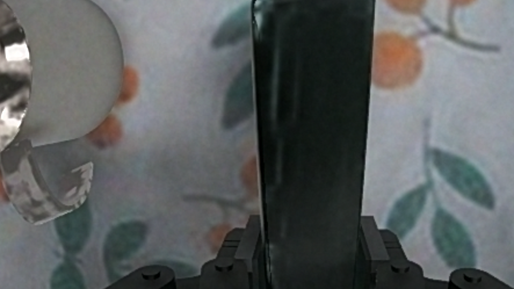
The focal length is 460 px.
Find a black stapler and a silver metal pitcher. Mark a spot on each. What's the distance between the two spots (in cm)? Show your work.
Black stapler: at (321, 209), depth ≈ 12.1 cm
Silver metal pitcher: at (85, 42), depth ≈ 16.6 cm
Gap across the image ≈ 11.6 cm
Depth gap = 16.6 - 12.1 = 4.5 cm
Total distance = sqrt(gap across the image^2 + depth gap^2) = sqrt(11.6^2 + 4.5^2) = 12.4 cm
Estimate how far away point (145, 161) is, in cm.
21.5
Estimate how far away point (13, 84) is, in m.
0.130
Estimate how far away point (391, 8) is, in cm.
19.7
